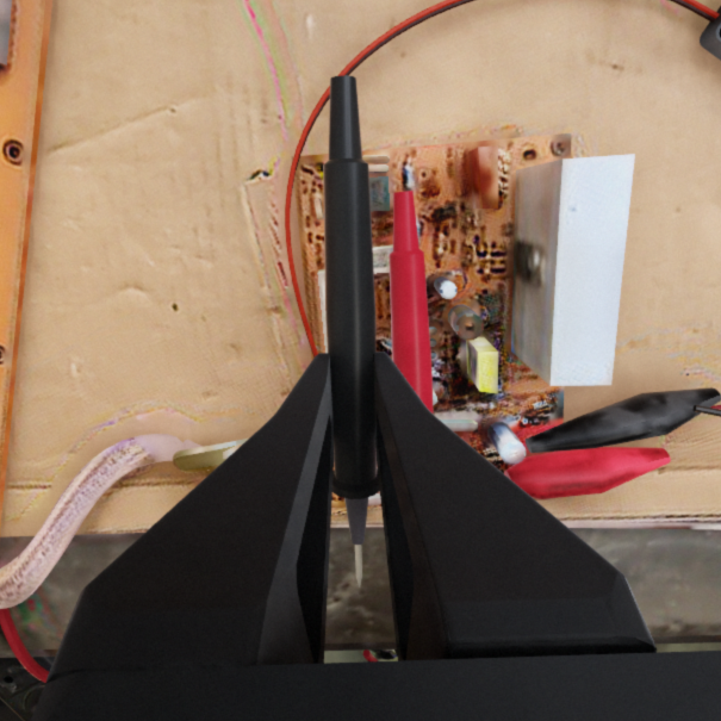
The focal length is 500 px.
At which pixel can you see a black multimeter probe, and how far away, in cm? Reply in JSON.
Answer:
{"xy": [350, 374], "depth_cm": 11.3}

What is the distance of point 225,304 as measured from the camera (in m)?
0.152

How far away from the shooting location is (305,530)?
0.101 m

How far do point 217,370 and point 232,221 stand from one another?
0.154 ft

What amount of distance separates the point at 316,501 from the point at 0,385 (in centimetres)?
11.8

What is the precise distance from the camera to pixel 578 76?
0.134 m

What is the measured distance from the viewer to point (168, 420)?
0.539 feet

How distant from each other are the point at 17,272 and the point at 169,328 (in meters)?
0.045

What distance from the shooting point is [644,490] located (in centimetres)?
17.4

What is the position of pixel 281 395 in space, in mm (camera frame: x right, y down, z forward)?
(-26, 11, 162)

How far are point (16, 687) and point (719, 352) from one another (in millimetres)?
444

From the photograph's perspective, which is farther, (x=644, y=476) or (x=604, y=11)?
(x=644, y=476)

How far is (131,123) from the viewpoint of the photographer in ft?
0.446

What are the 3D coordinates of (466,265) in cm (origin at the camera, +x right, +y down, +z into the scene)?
(3.1, -2.8, 14.6)

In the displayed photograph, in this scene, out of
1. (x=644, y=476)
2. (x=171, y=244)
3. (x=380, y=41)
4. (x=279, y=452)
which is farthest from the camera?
(x=644, y=476)

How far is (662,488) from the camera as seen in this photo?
0.570ft

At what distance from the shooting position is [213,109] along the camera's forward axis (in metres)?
0.135

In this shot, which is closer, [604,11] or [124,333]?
[604,11]

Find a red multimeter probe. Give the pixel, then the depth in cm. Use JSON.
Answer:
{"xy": [405, 342], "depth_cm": 13.9}
